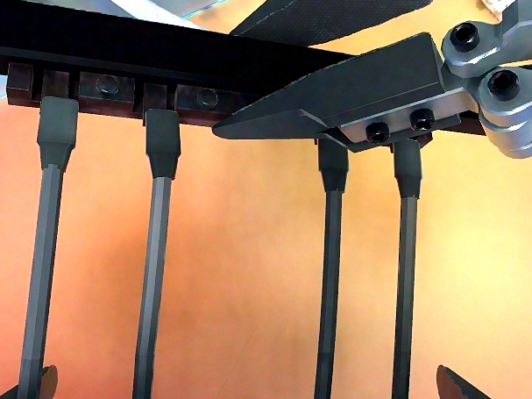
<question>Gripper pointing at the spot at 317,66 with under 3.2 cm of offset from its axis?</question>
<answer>No.</answer>
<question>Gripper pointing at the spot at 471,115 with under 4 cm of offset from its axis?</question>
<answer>No.</answer>
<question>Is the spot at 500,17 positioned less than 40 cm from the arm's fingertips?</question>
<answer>Yes.</answer>
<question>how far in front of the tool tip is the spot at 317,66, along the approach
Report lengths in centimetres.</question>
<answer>Around 1.6 cm.</answer>
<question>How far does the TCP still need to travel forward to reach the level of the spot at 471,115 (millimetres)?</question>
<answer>Around 25 mm.</answer>
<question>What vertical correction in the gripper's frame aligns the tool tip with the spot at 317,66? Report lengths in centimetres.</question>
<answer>Up 7.7 cm.</answer>
